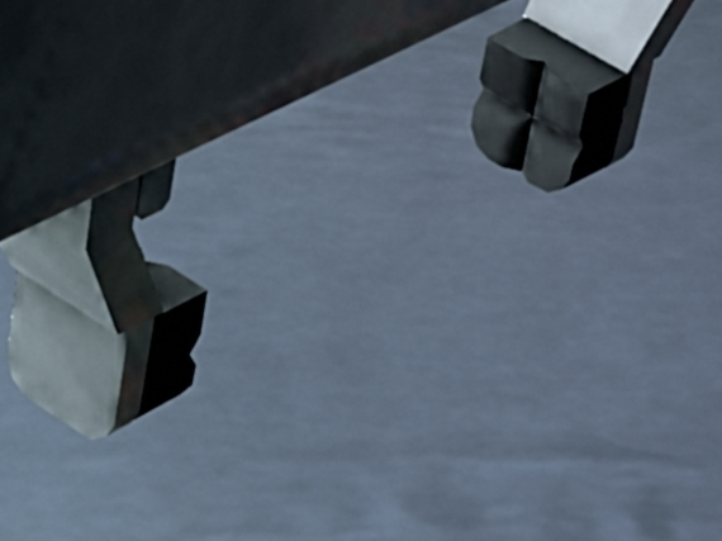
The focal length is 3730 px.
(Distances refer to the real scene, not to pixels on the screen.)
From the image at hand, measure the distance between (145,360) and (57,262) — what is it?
1.9 centimetres

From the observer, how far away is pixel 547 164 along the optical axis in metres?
0.50

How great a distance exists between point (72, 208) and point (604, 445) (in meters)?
0.31

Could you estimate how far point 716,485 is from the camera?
0.70 metres

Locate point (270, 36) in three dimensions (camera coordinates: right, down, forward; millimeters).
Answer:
(-10, -26, 409)

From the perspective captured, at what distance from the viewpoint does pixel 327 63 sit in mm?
422

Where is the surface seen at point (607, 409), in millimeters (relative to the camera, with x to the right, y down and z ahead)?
(48, 27, 720)

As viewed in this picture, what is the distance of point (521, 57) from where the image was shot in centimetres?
49.9

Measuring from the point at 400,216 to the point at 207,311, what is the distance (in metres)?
0.06

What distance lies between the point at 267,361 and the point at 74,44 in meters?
0.35

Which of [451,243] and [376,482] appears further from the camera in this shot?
[451,243]

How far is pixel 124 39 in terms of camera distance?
0.39 meters

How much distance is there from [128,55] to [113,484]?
12.12 inches

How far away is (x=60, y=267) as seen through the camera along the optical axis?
427mm

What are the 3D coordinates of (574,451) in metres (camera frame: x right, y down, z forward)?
(0.040, 0.034, 0.706)

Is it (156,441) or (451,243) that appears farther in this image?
(451,243)

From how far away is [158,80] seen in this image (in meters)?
0.40

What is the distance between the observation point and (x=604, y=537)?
2.229 ft

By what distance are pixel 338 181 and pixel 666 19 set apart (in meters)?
0.31

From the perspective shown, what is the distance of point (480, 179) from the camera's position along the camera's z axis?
2.644 feet
